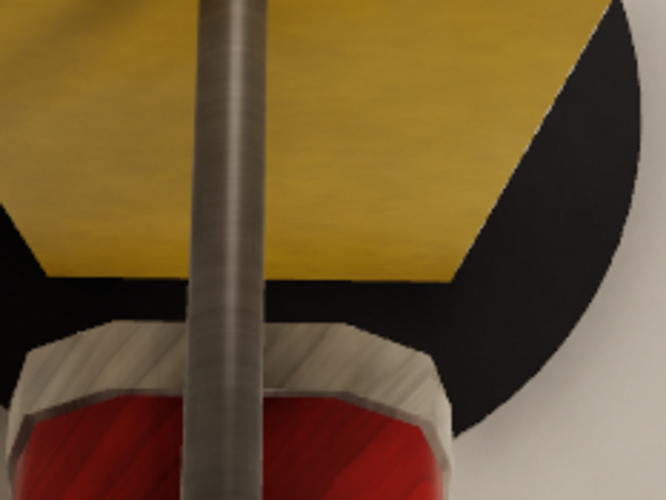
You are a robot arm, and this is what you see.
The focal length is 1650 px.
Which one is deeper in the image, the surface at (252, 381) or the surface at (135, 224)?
the surface at (135, 224)

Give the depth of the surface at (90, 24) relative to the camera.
0.147 m

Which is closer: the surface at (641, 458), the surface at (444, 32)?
the surface at (444, 32)

